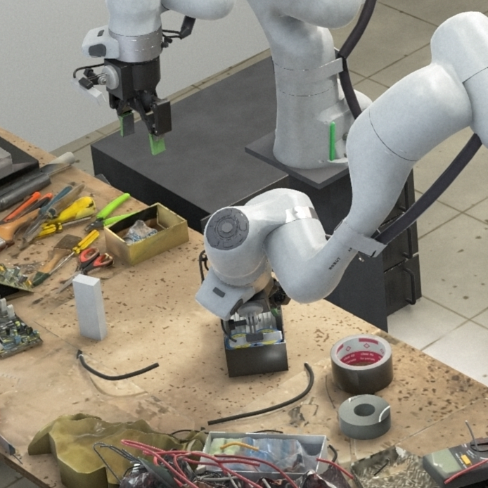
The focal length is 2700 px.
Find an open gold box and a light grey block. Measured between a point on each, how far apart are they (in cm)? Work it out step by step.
Open gold box: pixel (163, 222), depth ≈ 475.4 cm
Light grey block: pixel (88, 296), depth ≈ 444.0 cm
Gap across the image ≈ 17.5 cm
Depth gap = 475.4 − 444.0 = 31.4 cm
Distance = √(gap across the image² + depth gap²) = √(17.5² + 31.4²) = 35.9 cm
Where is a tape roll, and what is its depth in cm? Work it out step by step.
Location: (378, 349)
Edge pixels: (331, 366), (392, 361)
Apparent size = √((392 − 331)² + (366 − 361)²) = 61 px
Real size ≈ 9.7 cm
Distance from the camera = focal length × real size / apparent size = 2700 × 9.7 / 61 = 429.3 cm
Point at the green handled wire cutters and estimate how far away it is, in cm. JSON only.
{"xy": [116, 202], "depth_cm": 482.7}
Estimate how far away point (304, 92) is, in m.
4.779
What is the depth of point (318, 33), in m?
4.758
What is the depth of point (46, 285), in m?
4.642
